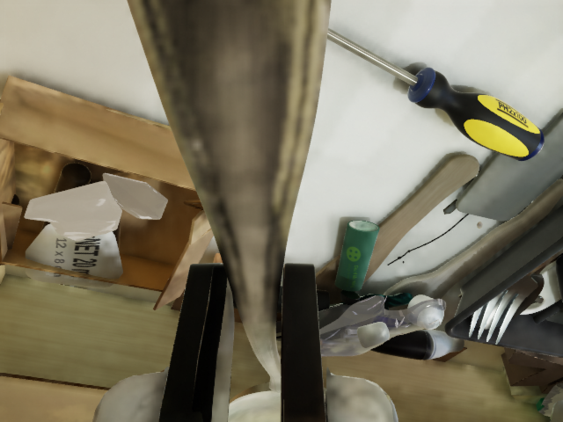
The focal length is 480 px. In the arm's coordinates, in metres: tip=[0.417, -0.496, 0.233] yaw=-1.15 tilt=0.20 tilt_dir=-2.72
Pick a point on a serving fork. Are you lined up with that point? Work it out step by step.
Serving fork: pixel (529, 283)
Spot straight below the gripper: above the image
Gap right in the image ≈ 0.232 m
Gap up in the image ≈ -0.288 m
Image right, in the arm's axes = (cos(yaw), sin(yaw)) = (cos(-1.15), sin(-1.15)) = (0.408, -0.913)
Image up, in the arm's axes = (-sin(yaw), cos(yaw)) = (0.913, 0.408)
Move = gap right · image right + gap up · image up = 0.232 · (0.408, -0.913) + (-0.288) · (0.913, 0.408) = (-0.168, -0.329) m
Target = tip + move = (0.417, -0.496) + (-0.168, -0.329) = (0.249, -0.825) m
Length of the move = √((-0.168)² + (-0.329)²) = 0.369 m
Lined up (within 0.02 m)? 0.369 ≥ 0.02, so no
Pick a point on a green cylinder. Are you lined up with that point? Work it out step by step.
Green cylinder: pixel (361, 233)
Spot straight below the gripper: above the image
Gap right in the image ≈ 0.069 m
Gap up in the image ≈ -0.215 m
Image right, in the arm's axes = (cos(yaw), sin(yaw)) = (cos(-1.15), sin(-1.15)) = (0.408, -0.913)
Image up, in the arm's axes = (-sin(yaw), cos(yaw)) = (0.913, 0.408)
Move = gap right · image right + gap up · image up = 0.069 · (0.408, -0.913) + (-0.215) · (0.913, 0.408) = (-0.168, -0.151) m
Target = tip + move = (0.417, -0.496) + (-0.168, -0.151) = (0.249, -0.647) m
Length of the move = √((-0.168)² + (-0.151)²) = 0.226 m
Lined up (within 0.02 m)? 0.226 ≥ 0.02, so no
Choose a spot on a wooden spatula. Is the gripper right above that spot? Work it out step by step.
Wooden spatula: pixel (413, 211)
Spot straight below the gripper: above the image
Gap right in the image ≈ 0.111 m
Gap up in the image ≈ -0.201 m
Image right, in the arm's axes = (cos(yaw), sin(yaw)) = (cos(-1.15), sin(-1.15)) = (0.408, -0.913)
Image up, in the arm's axes = (-sin(yaw), cos(yaw)) = (0.913, 0.408)
Move = gap right · image right + gap up · image up = 0.111 · (0.408, -0.913) + (-0.201) · (0.913, 0.408) = (-0.138, -0.183) m
Target = tip + move = (0.417, -0.496) + (-0.138, -0.183) = (0.279, -0.679) m
Length of the move = √((-0.138)² + (-0.183)²) = 0.229 m
Lined up (within 0.02 m)? 0.229 ≥ 0.02, so no
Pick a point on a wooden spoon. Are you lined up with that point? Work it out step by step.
Wooden spoon: pixel (472, 257)
Spot straight below the gripper: above the image
Gap right in the image ≈ 0.175 m
Gap up in the image ≈ -0.261 m
Image right, in the arm's axes = (cos(yaw), sin(yaw)) = (cos(-1.15), sin(-1.15)) = (0.408, -0.913)
Image up, in the arm's axes = (-sin(yaw), cos(yaw)) = (0.913, 0.408)
Move = gap right · image right + gap up · image up = 0.175 · (0.408, -0.913) + (-0.261) · (0.913, 0.408) = (-0.167, -0.266) m
Target = tip + move = (0.417, -0.496) + (-0.167, -0.266) = (0.250, -0.762) m
Length of the move = √((-0.167)² + (-0.266)²) = 0.314 m
Lined up (within 0.02 m)? 0.314 ≥ 0.02, so no
